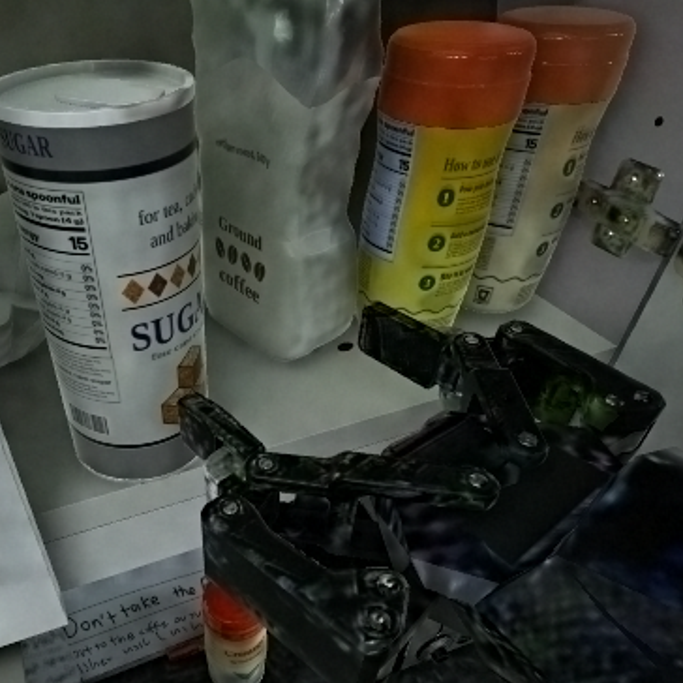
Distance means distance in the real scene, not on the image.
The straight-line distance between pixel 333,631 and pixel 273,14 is 0.28 meters.
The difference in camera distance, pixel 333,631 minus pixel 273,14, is -0.17 meters.
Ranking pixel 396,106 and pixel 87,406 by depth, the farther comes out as pixel 396,106.
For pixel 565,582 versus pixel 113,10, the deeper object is pixel 113,10.
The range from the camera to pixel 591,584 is 0.14 meters.
